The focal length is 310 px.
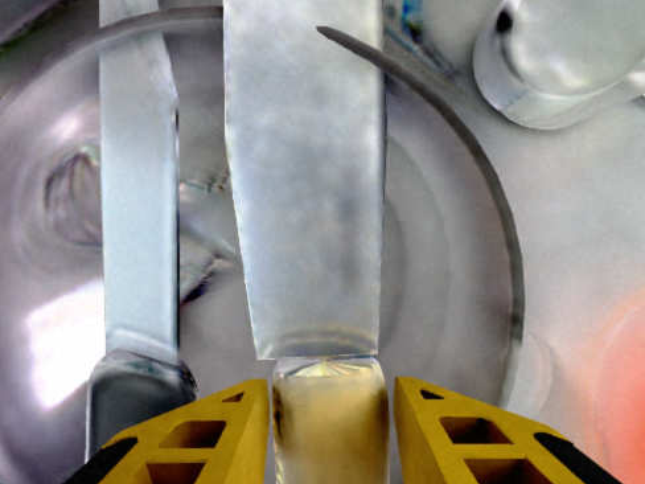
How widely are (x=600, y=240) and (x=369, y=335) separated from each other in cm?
16.0

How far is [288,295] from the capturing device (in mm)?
88

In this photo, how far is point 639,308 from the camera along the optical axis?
0.566 feet

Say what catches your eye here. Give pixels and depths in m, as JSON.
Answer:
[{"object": "black-handled knife", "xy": [148, 299], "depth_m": 0.096}, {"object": "yellow-handled knife", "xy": [300, 262], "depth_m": 0.088}]

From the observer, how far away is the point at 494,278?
0.309ft

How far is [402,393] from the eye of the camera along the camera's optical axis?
79 millimetres

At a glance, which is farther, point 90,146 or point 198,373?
point 198,373

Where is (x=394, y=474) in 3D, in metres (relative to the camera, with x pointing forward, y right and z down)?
(0.112, 0.025, 0.082)

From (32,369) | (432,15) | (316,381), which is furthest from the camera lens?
(432,15)

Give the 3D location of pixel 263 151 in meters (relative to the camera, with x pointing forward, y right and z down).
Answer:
(0.086, -0.016, -0.025)

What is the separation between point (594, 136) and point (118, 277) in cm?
22.7

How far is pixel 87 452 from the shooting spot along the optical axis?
95 mm

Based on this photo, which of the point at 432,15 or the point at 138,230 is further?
the point at 432,15

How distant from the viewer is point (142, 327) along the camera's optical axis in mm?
97

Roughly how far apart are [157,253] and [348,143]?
6.6 cm

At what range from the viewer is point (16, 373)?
12.0 centimetres

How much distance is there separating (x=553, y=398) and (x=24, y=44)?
0.298 metres

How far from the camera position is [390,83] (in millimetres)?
91
